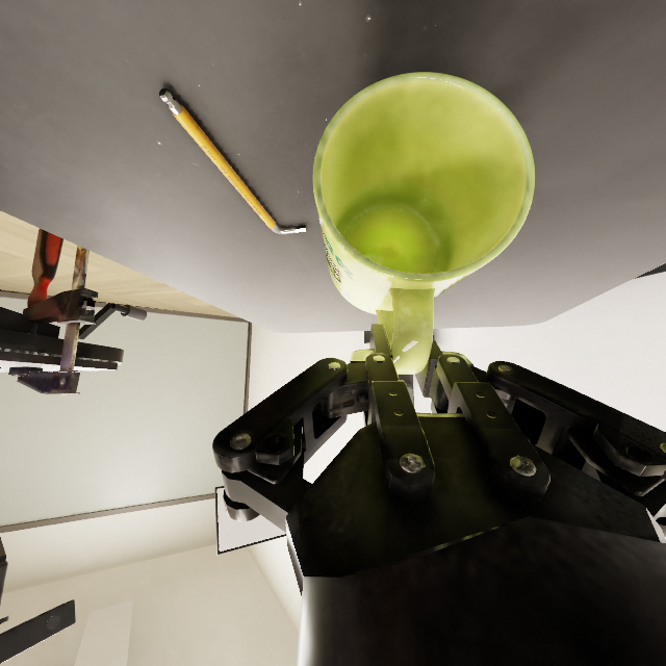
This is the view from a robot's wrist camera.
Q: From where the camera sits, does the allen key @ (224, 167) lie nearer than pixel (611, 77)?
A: No
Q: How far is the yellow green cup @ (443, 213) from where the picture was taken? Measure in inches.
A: 7.7 in
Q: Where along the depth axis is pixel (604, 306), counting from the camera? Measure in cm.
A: 85.1 cm
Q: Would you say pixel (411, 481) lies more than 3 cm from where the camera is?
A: Yes
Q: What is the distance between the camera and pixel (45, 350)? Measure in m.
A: 0.373 m
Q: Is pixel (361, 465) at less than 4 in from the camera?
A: Yes
